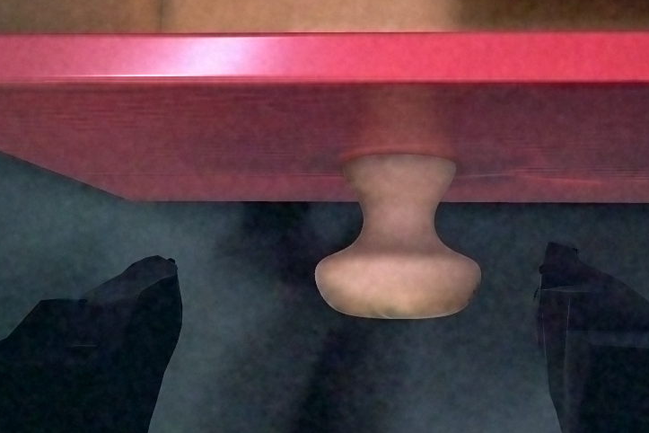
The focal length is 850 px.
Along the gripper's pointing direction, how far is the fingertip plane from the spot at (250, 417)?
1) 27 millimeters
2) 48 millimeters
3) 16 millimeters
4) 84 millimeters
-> 3
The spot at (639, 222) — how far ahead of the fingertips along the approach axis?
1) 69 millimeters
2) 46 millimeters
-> 2
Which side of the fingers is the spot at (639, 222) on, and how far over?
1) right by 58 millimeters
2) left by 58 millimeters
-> 1
